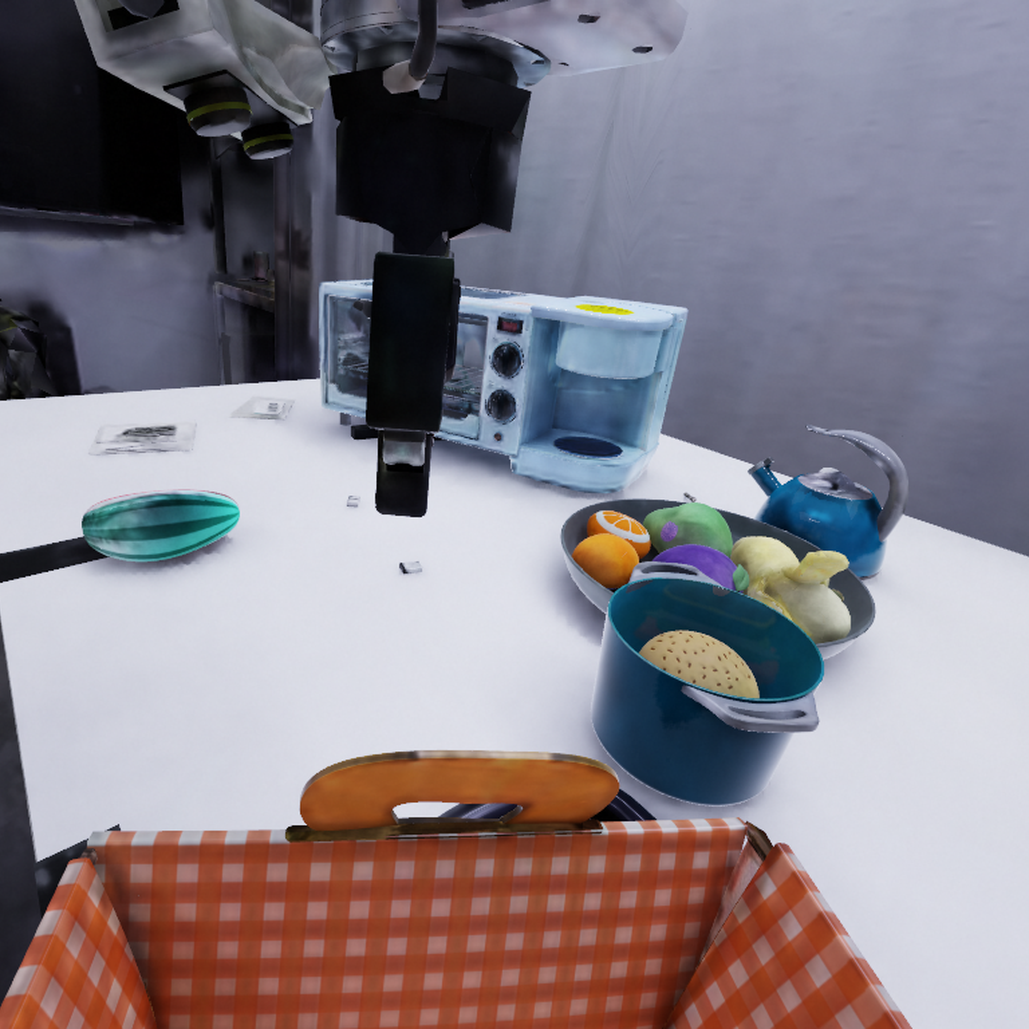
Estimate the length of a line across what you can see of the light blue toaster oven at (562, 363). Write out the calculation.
Real size ≈ 22.0 cm
Opposite edges: (541, 482), (575, 297)
Size in pixels = √((575 - 541)² + (482 - 297)²) = 188 px
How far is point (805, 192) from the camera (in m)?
1.152
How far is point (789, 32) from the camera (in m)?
1.117
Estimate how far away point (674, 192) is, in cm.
131.5
